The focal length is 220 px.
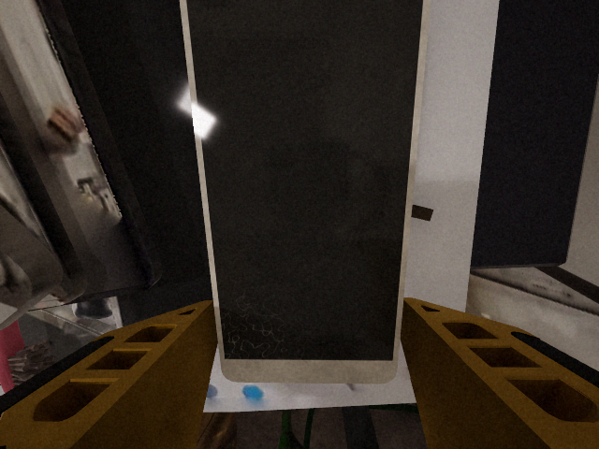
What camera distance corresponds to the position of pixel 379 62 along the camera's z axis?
6.8 cm

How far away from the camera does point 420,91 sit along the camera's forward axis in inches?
2.72

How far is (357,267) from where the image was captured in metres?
0.082

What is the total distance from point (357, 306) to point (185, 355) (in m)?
0.061

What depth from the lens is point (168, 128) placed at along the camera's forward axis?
0.089 m

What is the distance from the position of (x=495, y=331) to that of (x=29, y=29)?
0.520 feet

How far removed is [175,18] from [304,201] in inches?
3.15

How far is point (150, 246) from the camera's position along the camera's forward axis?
82 millimetres

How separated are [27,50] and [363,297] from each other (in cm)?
13.2

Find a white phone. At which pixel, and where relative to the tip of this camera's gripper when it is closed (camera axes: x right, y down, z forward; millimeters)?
[288,174], offset (-7, -52, -20)

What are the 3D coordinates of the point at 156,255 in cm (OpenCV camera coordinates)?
(-5.4, 1.2, 8.4)

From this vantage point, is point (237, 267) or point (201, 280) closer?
point (237, 267)

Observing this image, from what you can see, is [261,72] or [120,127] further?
[120,127]

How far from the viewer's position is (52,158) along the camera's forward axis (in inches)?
2.88

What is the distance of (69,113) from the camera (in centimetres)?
7.0

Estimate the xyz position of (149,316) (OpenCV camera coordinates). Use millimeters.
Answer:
(-75, 46, 111)

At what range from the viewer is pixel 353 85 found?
69mm

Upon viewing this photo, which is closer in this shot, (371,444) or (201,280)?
(201,280)
